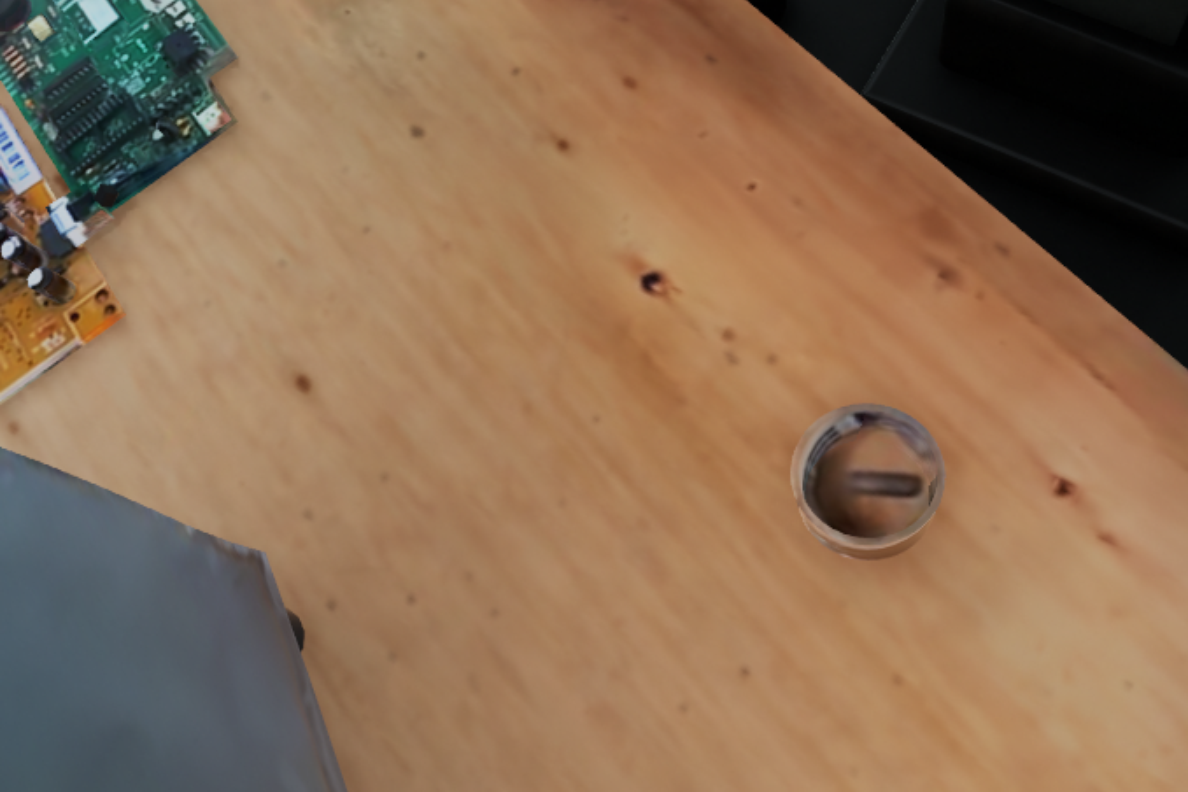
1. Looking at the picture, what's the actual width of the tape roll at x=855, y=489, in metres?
0.043 m
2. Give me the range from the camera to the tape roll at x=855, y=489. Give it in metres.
0.338 m
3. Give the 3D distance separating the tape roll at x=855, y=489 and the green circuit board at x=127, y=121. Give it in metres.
0.305 m
